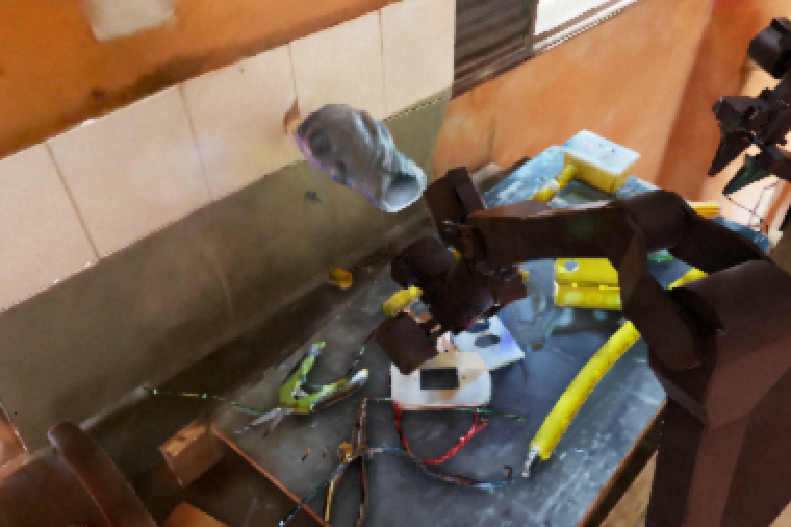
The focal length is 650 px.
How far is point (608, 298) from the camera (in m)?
0.882
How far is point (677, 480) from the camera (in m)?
0.435
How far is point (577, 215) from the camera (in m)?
0.452
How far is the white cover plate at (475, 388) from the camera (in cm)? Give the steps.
Actual size ≈ 12.4 cm
Edge pixels: (389, 382), (490, 378)
Size in pixels = √((490 - 389)² + (382 - 378)²) = 101 px
Distance from the camera = focal length · actual size / size in pixels = 650 · 12.4 / 101 = 79.8 cm
